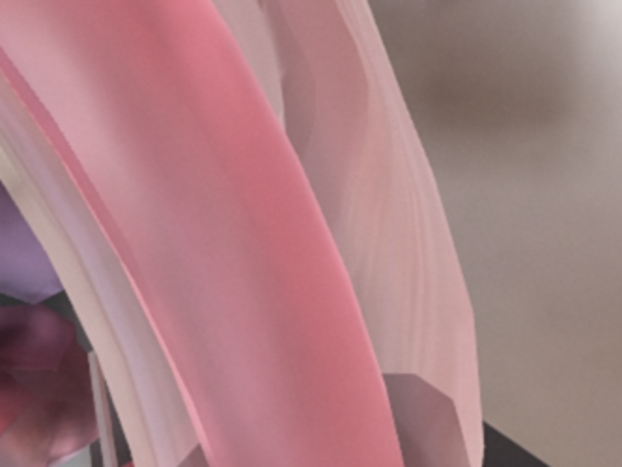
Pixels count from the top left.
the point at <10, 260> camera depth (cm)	21.5
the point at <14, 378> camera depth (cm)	19.0
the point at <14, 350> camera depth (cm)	19.9
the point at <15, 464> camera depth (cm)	18.9
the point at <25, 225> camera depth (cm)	21.1
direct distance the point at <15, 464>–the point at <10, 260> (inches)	1.7
